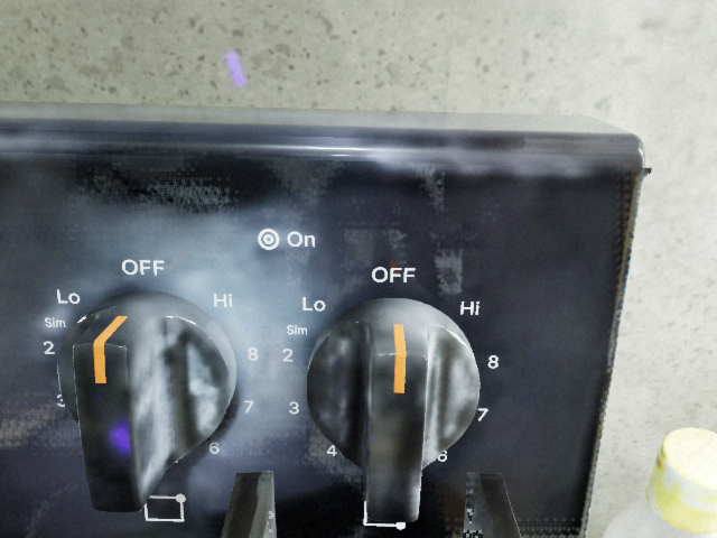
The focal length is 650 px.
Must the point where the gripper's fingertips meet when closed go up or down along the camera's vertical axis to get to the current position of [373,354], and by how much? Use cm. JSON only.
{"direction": "up", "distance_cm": 2.9}

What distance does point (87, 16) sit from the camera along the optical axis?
265mm

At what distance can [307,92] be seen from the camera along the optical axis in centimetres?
28.0

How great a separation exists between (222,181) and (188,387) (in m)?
0.06

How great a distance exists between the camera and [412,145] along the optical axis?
0.581 ft

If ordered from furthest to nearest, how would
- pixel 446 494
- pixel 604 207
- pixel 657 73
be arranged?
pixel 657 73
pixel 446 494
pixel 604 207

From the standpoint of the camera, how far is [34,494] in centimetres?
21.4

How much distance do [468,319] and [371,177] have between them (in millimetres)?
51

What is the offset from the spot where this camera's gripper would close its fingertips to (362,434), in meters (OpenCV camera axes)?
(-0.001, -0.003, 0.046)

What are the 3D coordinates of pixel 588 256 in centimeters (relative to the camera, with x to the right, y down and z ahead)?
(6.6, -0.4, 18.5)

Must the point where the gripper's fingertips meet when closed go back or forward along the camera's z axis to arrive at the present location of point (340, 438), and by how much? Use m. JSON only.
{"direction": "forward", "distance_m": 0.052}

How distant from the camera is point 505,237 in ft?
0.60

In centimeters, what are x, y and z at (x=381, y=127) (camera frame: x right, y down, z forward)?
(0.6, -4.0, 18.2)

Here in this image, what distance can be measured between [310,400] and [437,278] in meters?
0.05

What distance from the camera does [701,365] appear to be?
14.08 inches

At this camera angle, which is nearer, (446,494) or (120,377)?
(120,377)

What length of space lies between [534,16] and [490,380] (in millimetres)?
152

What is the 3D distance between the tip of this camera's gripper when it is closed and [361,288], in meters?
0.07

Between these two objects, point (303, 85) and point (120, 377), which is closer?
point (120, 377)

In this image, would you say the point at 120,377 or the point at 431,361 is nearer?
the point at 120,377

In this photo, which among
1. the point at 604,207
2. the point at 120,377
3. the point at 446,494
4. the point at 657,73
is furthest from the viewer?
the point at 657,73

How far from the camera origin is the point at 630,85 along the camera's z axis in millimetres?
274

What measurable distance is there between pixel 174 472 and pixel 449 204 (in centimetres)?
12.3

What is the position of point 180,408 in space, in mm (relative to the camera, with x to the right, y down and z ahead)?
(-52, 40, 188)

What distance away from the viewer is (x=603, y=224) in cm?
18.2

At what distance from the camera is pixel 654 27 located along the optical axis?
0.26 m

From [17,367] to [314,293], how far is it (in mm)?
95
